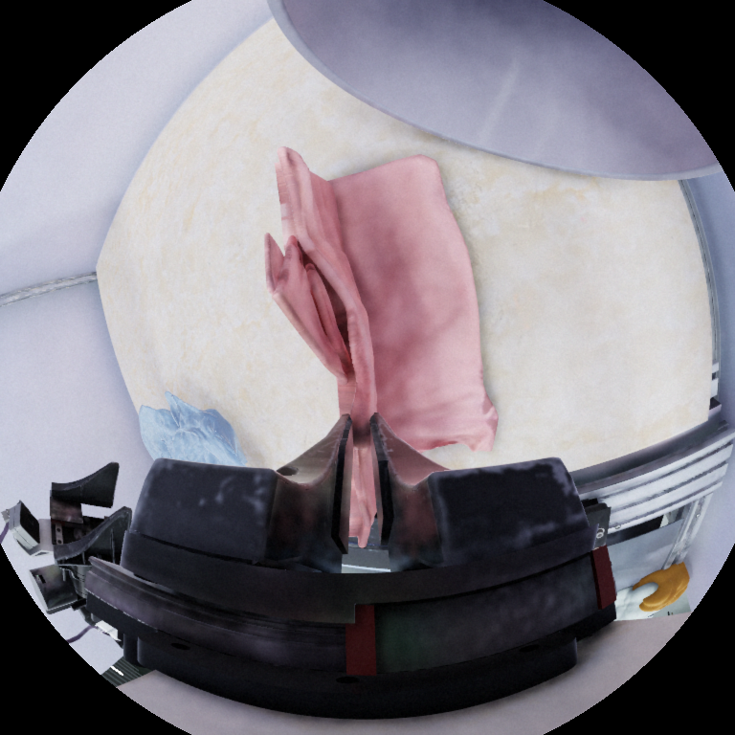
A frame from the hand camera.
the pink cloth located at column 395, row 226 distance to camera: 19.8 cm.
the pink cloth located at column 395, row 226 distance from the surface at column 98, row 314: 94.7 cm.
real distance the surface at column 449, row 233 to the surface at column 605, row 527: 34.0 cm.
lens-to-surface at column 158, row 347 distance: 43.7 cm.
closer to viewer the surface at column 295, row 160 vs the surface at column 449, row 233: The surface at column 295, row 160.
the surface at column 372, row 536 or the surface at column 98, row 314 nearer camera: The surface at column 372, row 536.
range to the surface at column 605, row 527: 19.1 cm.
